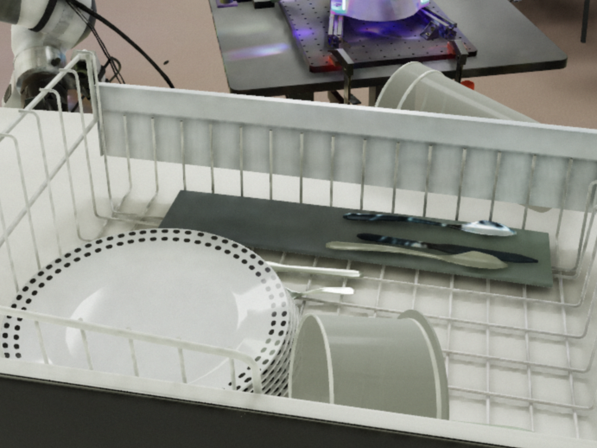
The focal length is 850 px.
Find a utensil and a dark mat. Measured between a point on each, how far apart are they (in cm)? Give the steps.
Utensil: at (481, 262), depth ≈ 87.2 cm
Dark mat: at (231, 220), depth ≈ 95.8 cm
Difference in the image plane ≈ 25.7 cm
Depth difference = 95.8 - 87.2 = 8.6 cm
Total distance = √(difference in the image plane² + depth difference²) = √(25.7² + 8.6²) = 27.1 cm
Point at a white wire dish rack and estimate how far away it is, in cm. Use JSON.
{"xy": [474, 142], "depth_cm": 89.2}
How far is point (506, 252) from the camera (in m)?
0.884
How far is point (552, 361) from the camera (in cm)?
76.8
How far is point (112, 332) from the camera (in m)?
0.560
